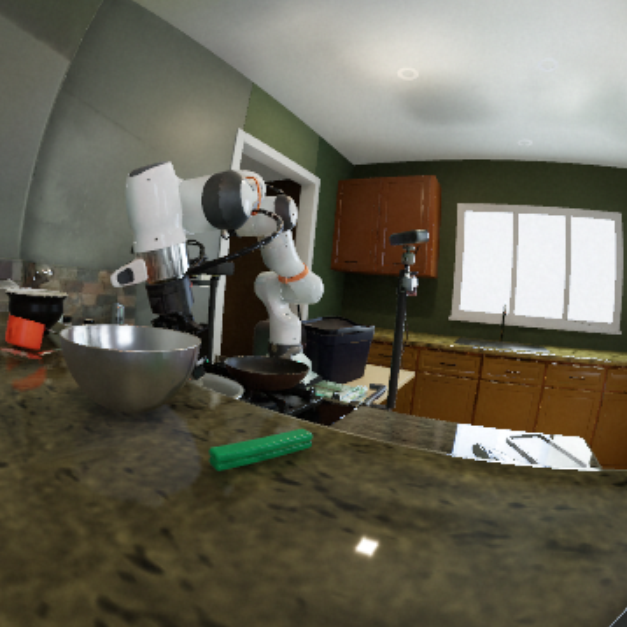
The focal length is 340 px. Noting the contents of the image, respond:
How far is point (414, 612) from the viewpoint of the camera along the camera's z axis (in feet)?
0.27

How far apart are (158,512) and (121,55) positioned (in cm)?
172.5

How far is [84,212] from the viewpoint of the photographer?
112.1 cm

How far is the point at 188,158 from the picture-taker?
1.52 m

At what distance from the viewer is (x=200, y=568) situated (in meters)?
0.10

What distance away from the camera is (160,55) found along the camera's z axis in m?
1.21

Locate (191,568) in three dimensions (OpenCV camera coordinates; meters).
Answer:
(-0.048, 0.098, 0.100)

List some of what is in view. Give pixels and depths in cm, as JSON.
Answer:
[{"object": "frying pan", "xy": [291, 372], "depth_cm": 85.6}, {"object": "green clip", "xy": [221, 454], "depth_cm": 17.9}, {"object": "red cup", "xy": [32, 335], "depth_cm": 31.8}, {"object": "stovetop grate", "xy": [309, 398], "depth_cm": 75.1}, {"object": "storage tub", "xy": [337, 356], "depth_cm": 132.9}, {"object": "black storage container", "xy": [344, 321], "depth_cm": 163.1}]

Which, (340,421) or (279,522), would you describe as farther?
(340,421)

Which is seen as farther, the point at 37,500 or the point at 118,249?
the point at 118,249

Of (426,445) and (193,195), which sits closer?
(193,195)

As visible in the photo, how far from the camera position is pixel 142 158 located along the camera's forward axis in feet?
4.27

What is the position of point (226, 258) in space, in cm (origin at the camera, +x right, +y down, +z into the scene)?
(-11.4, -7.1, 43.3)

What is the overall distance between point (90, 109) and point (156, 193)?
3.691ft

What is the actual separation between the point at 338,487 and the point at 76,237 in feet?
4.58

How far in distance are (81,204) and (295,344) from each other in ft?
3.36

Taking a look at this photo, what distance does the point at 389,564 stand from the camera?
111mm

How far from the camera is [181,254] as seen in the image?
0.48 meters
